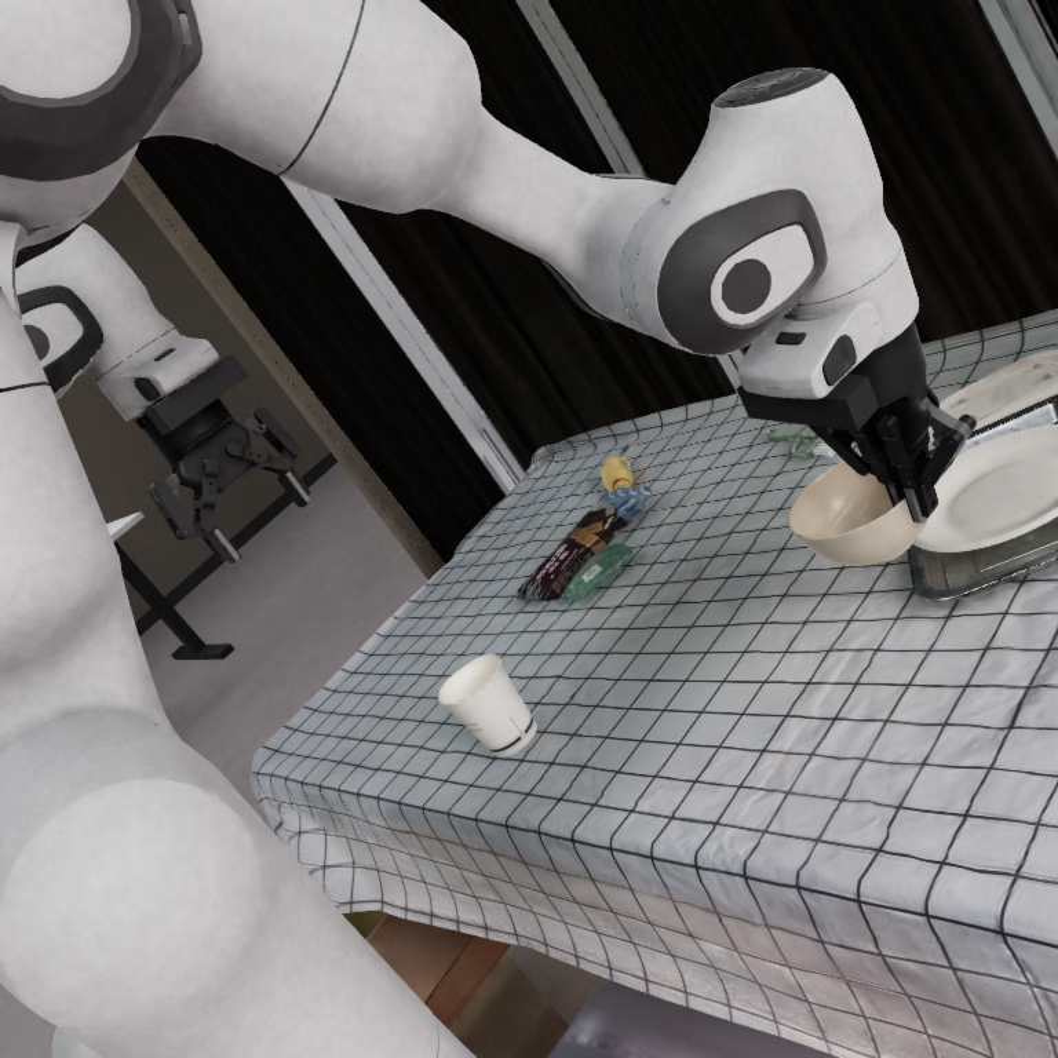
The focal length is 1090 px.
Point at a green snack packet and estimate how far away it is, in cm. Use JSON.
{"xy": [587, 572], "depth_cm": 128.3}
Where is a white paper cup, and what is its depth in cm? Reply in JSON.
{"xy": [504, 726], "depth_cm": 106.3}
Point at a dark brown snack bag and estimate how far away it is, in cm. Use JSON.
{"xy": [591, 526], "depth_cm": 137.0}
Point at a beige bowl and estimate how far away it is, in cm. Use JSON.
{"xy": [838, 513], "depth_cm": 91.9}
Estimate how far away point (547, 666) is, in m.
1.192
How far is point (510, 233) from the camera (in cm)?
69.9
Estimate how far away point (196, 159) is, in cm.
196.9
